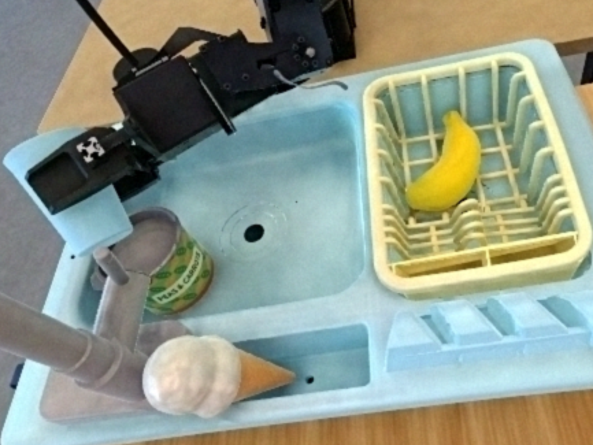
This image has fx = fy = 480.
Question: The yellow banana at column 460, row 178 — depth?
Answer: 32.9 cm

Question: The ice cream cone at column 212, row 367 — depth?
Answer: 25.7 cm

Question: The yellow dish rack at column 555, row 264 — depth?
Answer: 24.9 cm

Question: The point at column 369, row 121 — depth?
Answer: 35.1 cm

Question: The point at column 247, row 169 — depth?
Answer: 45.4 cm

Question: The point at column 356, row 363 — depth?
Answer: 30.7 cm

